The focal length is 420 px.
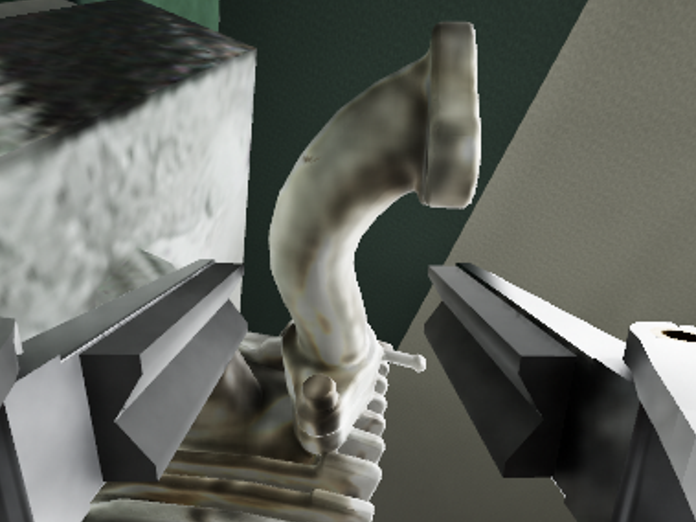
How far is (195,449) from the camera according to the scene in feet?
0.455

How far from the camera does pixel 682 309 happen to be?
85.0 cm

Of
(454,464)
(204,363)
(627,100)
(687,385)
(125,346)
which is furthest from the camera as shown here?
(454,464)

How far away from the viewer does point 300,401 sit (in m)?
0.116

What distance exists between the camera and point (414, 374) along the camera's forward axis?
123.2 centimetres

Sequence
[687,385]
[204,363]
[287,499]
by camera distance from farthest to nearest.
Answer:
1. [287,499]
2. [204,363]
3. [687,385]

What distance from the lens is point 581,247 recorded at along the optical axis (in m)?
0.855

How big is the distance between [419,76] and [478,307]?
4.7 centimetres

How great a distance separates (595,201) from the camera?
2.626 feet

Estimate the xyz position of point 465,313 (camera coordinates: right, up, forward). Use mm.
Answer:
(22, -11, 79)

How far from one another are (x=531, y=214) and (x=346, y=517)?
33.10 inches

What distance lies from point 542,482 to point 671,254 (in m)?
0.908

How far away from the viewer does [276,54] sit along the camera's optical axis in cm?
86.5

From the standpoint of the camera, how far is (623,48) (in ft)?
2.215

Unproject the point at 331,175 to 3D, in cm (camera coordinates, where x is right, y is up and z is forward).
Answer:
(-0.4, 1.8, 9.7)

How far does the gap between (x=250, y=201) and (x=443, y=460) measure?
109.5 centimetres

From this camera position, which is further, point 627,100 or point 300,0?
point 300,0

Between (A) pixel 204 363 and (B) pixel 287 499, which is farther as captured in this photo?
(B) pixel 287 499

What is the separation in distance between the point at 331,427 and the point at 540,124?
0.786 m

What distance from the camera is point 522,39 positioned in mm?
715

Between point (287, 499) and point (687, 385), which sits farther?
point (287, 499)

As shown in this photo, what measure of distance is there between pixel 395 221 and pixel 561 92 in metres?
0.390

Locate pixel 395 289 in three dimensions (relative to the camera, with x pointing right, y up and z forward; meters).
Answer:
(0.123, -0.083, 1.079)
